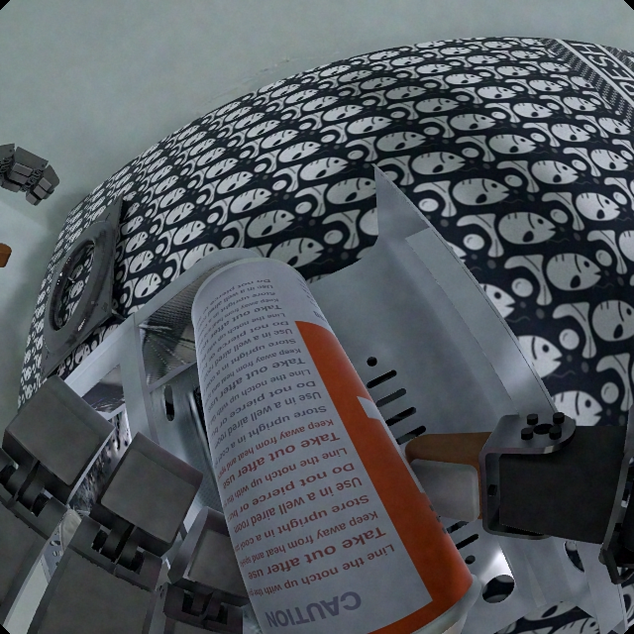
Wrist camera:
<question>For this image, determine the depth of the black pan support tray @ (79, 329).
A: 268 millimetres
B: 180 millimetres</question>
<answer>A: 268 millimetres</answer>
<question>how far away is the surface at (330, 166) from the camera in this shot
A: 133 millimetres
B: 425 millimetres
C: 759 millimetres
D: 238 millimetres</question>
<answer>D: 238 millimetres</answer>
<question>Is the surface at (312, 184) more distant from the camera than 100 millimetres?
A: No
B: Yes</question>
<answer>B: Yes</answer>
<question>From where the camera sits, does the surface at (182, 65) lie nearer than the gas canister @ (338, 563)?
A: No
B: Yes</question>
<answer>A: No</answer>
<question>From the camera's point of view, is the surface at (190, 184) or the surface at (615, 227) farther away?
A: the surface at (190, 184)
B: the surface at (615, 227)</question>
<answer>A: the surface at (190, 184)</answer>
